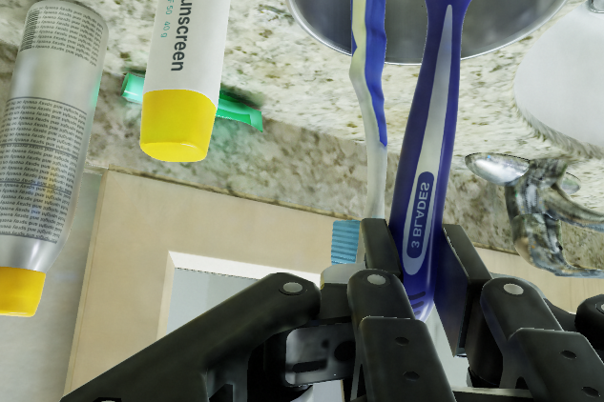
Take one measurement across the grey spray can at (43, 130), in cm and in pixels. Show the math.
Actual span: about 16.7 cm
Endpoints: (16, 267), (69, 3)
Span in the image = sqrt((69 - 16)^2 + (267 - 3)^2) = 269 px
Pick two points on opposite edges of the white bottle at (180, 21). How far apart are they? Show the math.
Actual span: about 3.8 cm
Endpoints: (154, 17), (226, 29)
Span in the image = sqrt((226 - 154)^2 + (29 - 17)^2) = 73 px
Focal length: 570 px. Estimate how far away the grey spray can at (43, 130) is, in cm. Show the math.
Distance = focal length * actual span / span in the image = 570 * 16.7 / 269 = 35.4 cm
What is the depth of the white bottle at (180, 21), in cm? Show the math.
Distance = focal length * actual span / span in the image = 570 * 3.8 / 73 = 29.7 cm
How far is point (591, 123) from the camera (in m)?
0.596
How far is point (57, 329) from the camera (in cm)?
41.4
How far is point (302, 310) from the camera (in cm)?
11.3
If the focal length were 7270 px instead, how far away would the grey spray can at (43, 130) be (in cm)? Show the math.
Distance = focal length * actual span / span in the image = 7270 * 16.7 / 269 = 451.3 cm
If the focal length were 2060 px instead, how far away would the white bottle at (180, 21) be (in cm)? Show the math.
Distance = focal length * actual span / span in the image = 2060 * 3.8 / 73 = 107.2 cm
